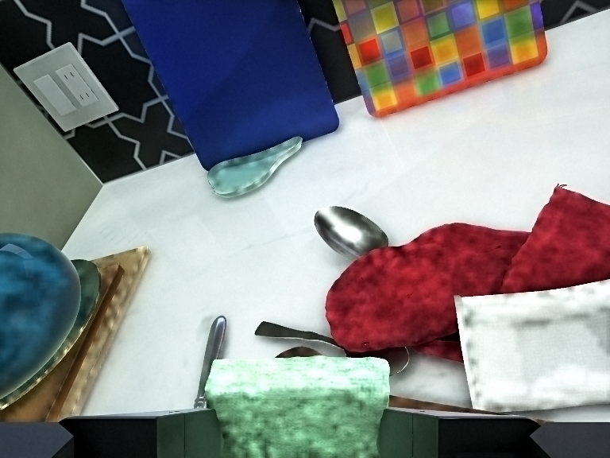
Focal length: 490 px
### Along the viewing direction, how far away is pixel (122, 46) in mm?
728 mm.

### For the light teal dish @ (229, 181) and the metal spoon @ (357, 234), how much farther from the camera is the first in mm?
210 mm.

### How far is pixel (86, 254) from where the picture was taken in mm?
738 mm.

### Tell me how far into the scene the wooden board @ (138, 256) sits, measured from the camera. Measure in mm.
648 mm.

